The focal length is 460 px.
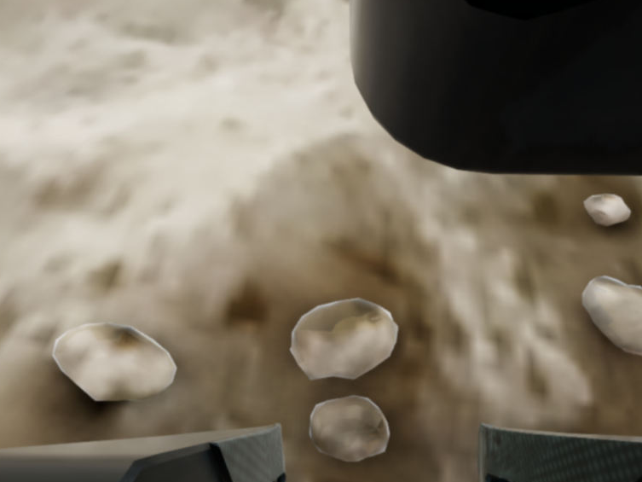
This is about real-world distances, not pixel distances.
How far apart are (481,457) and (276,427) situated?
48 millimetres

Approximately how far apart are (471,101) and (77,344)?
0.343 ft

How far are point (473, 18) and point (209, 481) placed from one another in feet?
0.163

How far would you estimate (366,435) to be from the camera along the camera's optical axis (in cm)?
10.7

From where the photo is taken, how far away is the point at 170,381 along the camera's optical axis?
0.106 m

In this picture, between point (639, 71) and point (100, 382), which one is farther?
point (100, 382)

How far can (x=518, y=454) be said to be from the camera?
0.080m

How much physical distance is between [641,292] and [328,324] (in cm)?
8.3

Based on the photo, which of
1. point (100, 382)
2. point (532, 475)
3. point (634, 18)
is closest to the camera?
point (634, 18)

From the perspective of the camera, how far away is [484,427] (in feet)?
0.323

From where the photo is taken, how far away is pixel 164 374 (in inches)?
4.08

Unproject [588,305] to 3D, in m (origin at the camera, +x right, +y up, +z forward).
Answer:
(0.073, -0.018, 0.125)

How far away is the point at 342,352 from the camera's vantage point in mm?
107

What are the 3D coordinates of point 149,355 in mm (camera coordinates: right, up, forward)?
(-38, -26, 103)

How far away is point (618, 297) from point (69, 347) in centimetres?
13.5

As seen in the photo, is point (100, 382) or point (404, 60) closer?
point (404, 60)

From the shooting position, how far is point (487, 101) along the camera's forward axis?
0.019m

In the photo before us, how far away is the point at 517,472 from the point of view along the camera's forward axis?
0.081 meters

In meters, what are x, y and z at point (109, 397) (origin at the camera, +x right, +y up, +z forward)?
(-0.046, -0.034, 0.100)

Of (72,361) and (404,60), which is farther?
(72,361)

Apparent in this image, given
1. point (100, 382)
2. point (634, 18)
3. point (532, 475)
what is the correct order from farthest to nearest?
point (100, 382)
point (532, 475)
point (634, 18)

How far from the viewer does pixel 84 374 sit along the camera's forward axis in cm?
9.9
